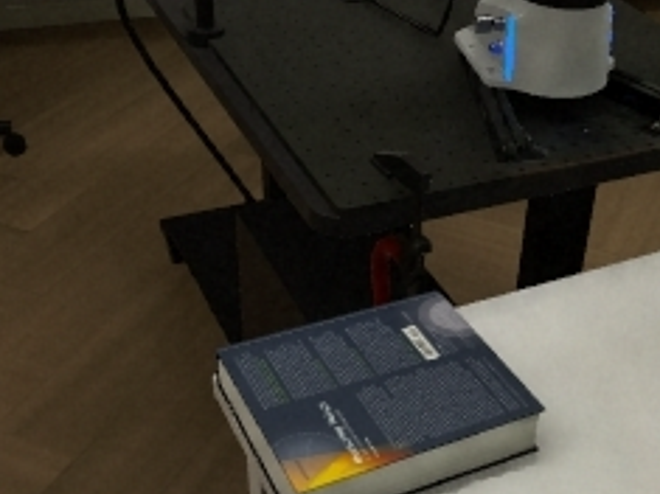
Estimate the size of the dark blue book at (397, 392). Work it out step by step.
Actual span ≈ 24.2 cm
Opposite edges: (250, 444), (499, 357)
Apparent span = √((499 - 250)² + (444 - 357)²) = 264 px
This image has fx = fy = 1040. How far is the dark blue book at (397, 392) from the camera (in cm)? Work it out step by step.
Distance from the camera = focal length · actual span / apparent span = 1040 · 24.2 / 264 = 95.3 cm
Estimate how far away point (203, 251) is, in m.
2.24
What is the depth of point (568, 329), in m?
1.10
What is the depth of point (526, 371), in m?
1.04
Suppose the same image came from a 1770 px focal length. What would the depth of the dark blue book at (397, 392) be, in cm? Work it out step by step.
Distance from the camera = focal length · actual span / apparent span = 1770 · 24.2 / 264 = 162.2 cm
